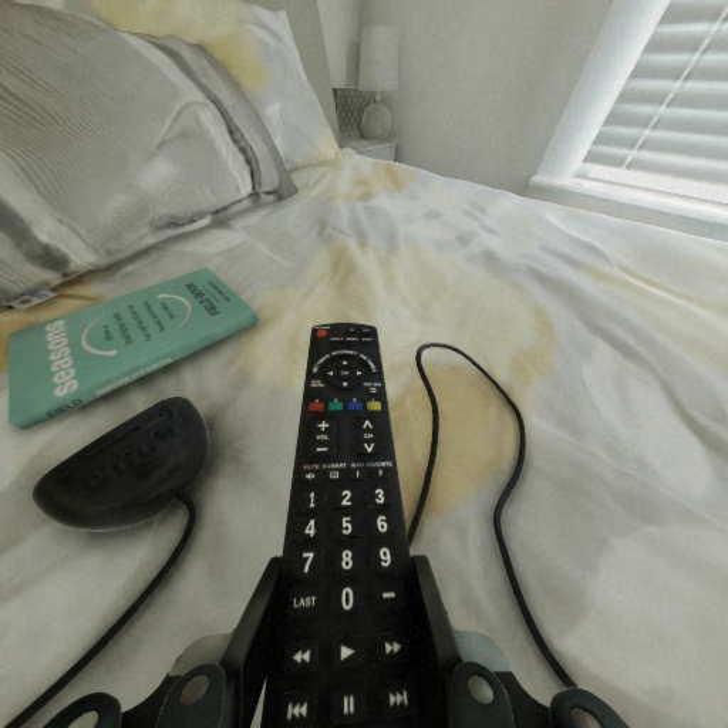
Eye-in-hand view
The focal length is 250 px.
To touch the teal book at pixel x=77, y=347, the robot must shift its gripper 311 mm left, 107 mm up and 172 mm forward.
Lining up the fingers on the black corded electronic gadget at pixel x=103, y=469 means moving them 176 mm left and 13 mm up.
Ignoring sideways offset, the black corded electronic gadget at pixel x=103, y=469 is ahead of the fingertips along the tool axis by 72 mm.
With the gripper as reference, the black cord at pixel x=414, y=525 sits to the right.
